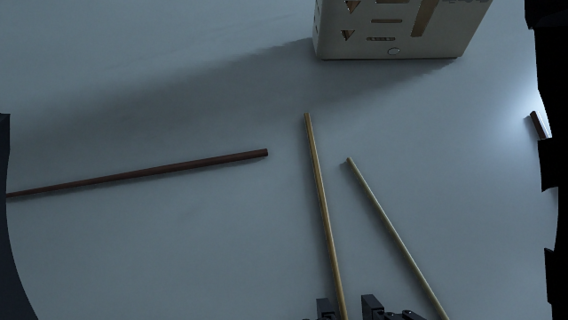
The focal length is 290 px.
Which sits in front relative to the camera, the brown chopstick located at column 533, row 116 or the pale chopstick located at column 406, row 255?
The pale chopstick.
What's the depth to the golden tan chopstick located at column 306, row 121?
Roughly 31.6 cm.
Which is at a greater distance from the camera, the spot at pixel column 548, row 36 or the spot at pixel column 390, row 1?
The spot at pixel column 390, row 1.
